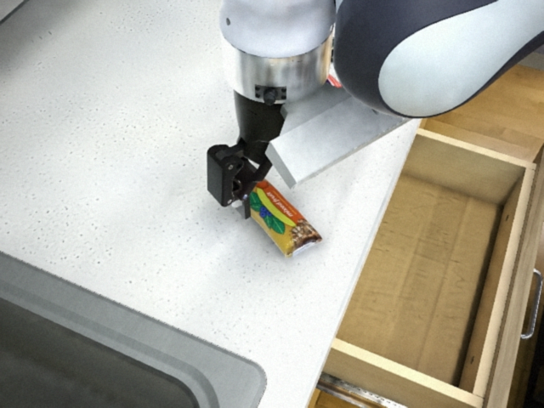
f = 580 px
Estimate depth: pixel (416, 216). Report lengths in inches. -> About 33.6 inches
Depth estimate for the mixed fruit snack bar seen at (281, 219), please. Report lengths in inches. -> About 24.8 inches
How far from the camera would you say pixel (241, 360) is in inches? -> About 22.0 inches
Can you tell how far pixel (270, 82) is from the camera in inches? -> About 17.2 inches
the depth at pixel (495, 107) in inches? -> About 78.2 inches
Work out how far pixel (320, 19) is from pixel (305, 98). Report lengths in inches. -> About 2.6 inches
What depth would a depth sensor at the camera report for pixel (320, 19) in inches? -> About 16.3 inches
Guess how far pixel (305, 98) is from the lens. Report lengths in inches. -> About 18.1 inches
